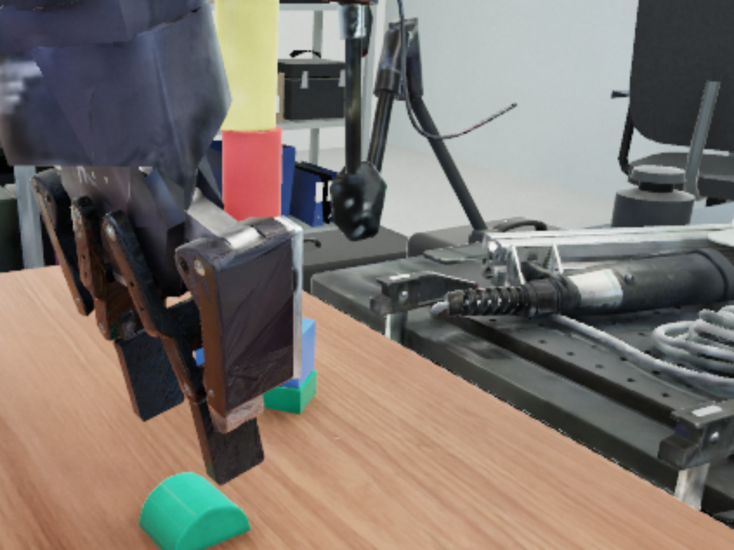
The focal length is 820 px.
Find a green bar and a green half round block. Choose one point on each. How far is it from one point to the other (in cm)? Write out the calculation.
Green bar: pixel (288, 403), depth ~ 43.3 cm
Green half round block: pixel (198, 524), depth ~ 32.0 cm
Difference across the image ~ 5.5 cm
Depth difference = 43.3 - 32.0 = 11.3 cm
Straight-line distance = sqrt(difference across the image**2 + depth difference**2) = sqrt(5.5**2 + 11.3**2) = 12.6 cm
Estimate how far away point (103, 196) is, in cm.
27.2
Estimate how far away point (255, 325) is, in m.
0.239
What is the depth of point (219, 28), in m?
0.380
